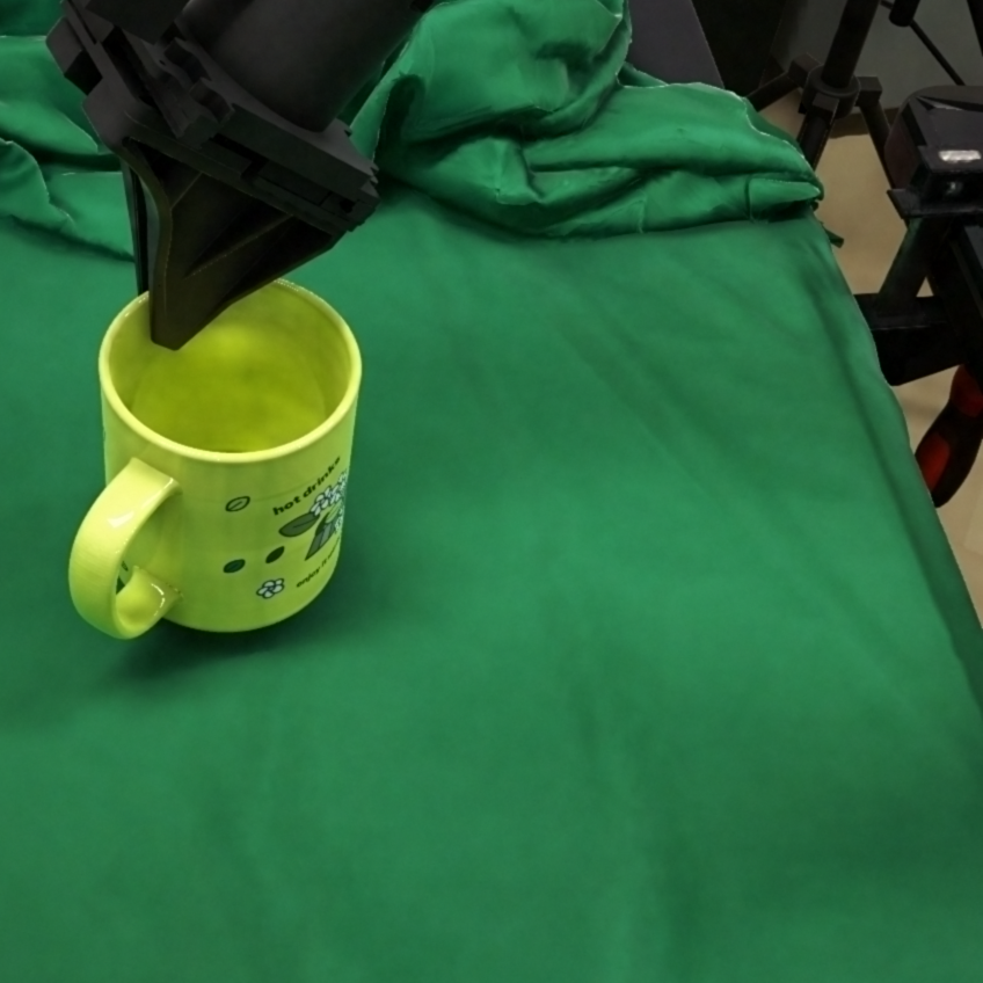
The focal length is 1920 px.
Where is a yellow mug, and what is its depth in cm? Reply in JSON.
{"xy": [250, 477], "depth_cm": 60.8}
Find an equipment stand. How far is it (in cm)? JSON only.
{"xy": [821, 94], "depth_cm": 149.6}
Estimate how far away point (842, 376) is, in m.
0.81
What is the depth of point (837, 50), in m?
1.48
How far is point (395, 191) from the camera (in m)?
0.86
